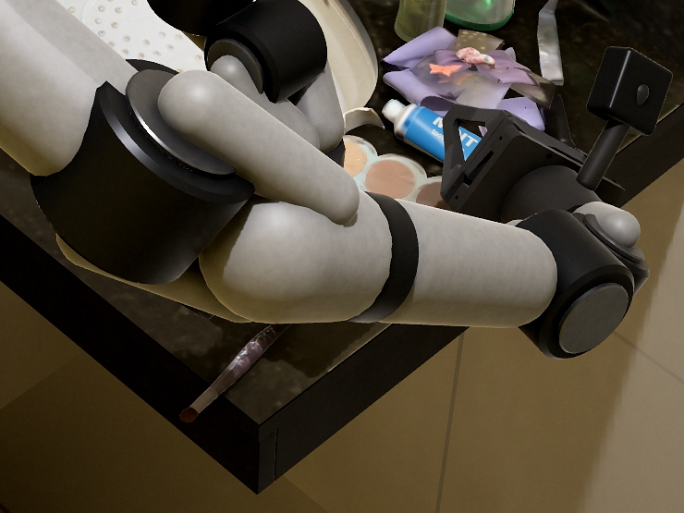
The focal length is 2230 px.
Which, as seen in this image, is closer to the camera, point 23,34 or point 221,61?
point 23,34

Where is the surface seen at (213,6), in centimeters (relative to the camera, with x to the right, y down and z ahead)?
(-7.4, -14.4, 128.6)

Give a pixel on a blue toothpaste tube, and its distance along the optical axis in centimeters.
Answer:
[411, 128], 153.5 centimeters

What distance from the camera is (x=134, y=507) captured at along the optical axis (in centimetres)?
242.5

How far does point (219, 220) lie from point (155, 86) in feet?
0.22

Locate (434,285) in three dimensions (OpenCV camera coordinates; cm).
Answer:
(4.5, 1.4, 108.7)

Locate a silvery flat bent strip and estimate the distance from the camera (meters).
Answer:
[544, 45], 1.621 meters

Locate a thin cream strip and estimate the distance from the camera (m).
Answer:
[361,114], 1.552 m

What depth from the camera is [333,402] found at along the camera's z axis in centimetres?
145.5

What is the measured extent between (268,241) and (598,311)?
24.5 cm

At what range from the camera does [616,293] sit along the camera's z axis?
1.18 meters

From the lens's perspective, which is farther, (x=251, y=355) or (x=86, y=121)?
(x=251, y=355)

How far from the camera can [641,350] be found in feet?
6.14

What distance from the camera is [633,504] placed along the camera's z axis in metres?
2.00

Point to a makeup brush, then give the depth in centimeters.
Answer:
[221,383], 139.0 centimeters

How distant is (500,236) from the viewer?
1.14 meters

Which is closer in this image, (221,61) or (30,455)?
(221,61)

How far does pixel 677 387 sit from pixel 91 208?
971 mm

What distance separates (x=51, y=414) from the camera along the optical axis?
8.218 feet

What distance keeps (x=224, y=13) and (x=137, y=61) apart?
282 mm

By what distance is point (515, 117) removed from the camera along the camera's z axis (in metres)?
1.34
